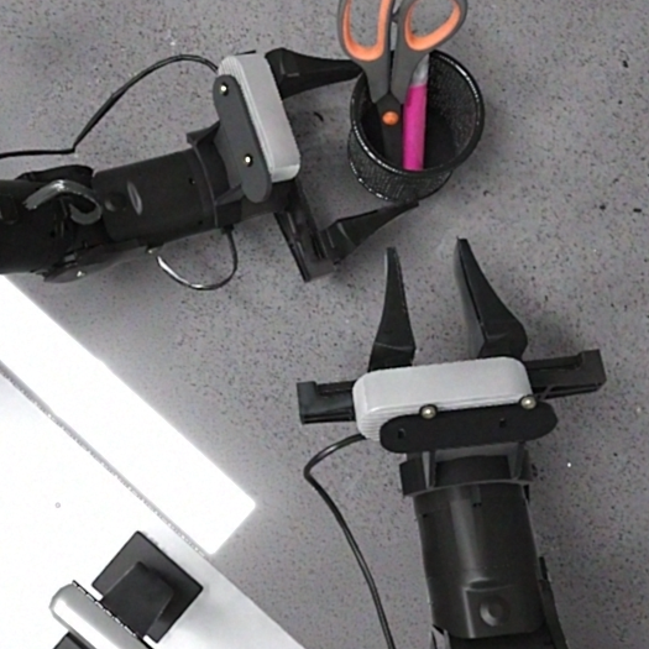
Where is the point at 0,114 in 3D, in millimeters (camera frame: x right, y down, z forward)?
(-249, -162, 720)

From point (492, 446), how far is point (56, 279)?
0.302m

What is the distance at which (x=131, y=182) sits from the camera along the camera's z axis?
1.942 ft

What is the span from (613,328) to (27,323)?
1.441 feet

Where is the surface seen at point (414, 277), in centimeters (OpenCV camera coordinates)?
(6.8, -3.5, 71.7)

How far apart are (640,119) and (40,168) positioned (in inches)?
18.08

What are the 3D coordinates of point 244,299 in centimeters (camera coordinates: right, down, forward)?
(-6.1, -1.9, 71.3)

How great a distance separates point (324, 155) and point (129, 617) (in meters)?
0.363

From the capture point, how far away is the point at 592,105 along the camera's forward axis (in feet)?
2.398

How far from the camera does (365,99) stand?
0.677 metres

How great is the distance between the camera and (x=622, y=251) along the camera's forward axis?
72.3 cm

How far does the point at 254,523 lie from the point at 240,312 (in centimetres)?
15.7

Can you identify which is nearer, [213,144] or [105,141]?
[213,144]

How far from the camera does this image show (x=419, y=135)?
668mm

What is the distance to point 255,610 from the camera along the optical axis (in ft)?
2.605

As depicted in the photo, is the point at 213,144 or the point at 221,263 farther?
the point at 221,263

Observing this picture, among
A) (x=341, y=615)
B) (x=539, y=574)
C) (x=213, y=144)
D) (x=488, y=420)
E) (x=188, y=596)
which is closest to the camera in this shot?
(x=488, y=420)

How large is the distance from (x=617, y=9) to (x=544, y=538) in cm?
40.5

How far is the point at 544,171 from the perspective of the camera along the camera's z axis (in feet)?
2.383

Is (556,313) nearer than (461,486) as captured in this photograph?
No

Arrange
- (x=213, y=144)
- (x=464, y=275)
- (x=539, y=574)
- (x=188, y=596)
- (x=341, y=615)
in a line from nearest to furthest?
(x=539, y=574), (x=464, y=275), (x=213, y=144), (x=341, y=615), (x=188, y=596)

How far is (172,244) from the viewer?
2.346 ft

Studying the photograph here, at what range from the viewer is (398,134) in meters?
0.662
